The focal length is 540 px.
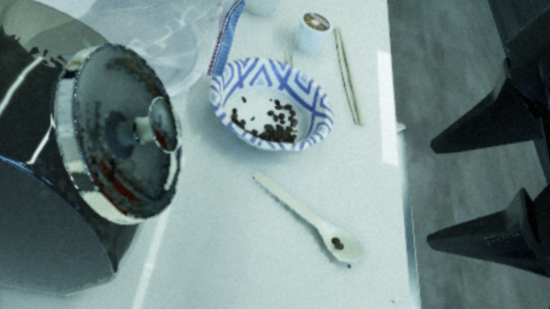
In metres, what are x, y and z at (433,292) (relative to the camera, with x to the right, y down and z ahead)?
(0.490, 0.427, 1.669)

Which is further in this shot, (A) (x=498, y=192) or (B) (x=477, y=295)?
(A) (x=498, y=192)

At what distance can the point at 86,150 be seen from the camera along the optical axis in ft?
1.095

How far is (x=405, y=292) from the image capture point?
22.21 inches

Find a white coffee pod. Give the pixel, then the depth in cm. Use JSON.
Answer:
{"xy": [317, 22], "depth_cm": 76.2}

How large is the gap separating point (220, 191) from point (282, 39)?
306mm

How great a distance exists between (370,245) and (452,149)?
0.222 metres

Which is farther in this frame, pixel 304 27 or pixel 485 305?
pixel 485 305

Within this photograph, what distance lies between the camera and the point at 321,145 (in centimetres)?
66.9

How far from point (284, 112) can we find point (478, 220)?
0.394m

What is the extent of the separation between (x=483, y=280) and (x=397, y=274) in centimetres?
133.7

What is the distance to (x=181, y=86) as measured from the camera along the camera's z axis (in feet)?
2.068

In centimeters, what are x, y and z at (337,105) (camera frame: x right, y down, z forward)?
(8.4, -6.6, 72.9)

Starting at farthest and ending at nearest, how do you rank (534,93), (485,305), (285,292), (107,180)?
1. (485,305)
2. (285,292)
3. (107,180)
4. (534,93)

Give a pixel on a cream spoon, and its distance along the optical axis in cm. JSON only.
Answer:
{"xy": [355, 252], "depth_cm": 56.8}

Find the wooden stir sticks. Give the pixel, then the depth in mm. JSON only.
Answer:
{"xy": [356, 100], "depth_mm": 742}

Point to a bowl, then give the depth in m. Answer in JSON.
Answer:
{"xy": [227, 93], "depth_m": 0.655}

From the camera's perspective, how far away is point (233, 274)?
1.693 feet

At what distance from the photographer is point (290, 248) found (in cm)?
55.6

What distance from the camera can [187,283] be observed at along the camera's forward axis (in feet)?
1.627

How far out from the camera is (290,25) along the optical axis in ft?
2.682
